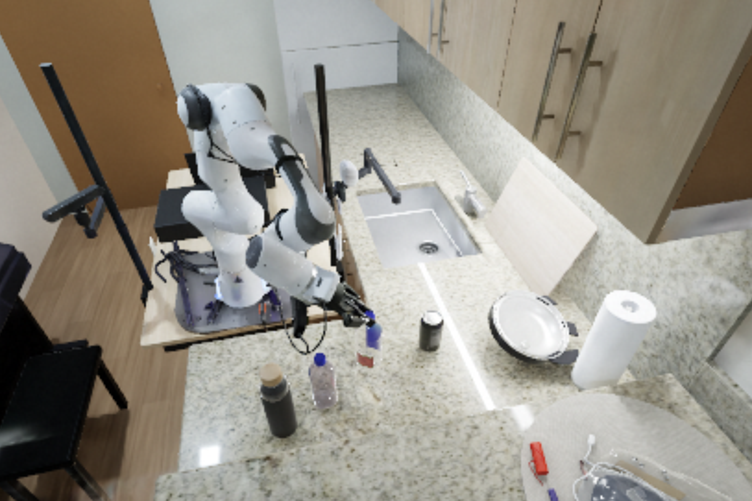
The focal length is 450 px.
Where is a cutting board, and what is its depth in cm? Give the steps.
Position in the image: (536, 217)
Edge pixels: (506, 258), (565, 196)
Size in the image = √((565 - 506)² + (258 - 196)²) = 86 px
True size ≈ 30.2 cm
Depth = focal length · true size / size in the image = 450 · 30.2 / 86 = 158.0 cm
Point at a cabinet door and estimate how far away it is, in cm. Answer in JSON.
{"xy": [673, 54], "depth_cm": 62.1}
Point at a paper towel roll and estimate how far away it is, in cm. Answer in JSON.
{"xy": [597, 372], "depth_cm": 114.4}
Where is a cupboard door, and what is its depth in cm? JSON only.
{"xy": [492, 10], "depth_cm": 108.4}
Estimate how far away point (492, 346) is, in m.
1.339
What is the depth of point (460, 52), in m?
1.294
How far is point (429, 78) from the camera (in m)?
2.473
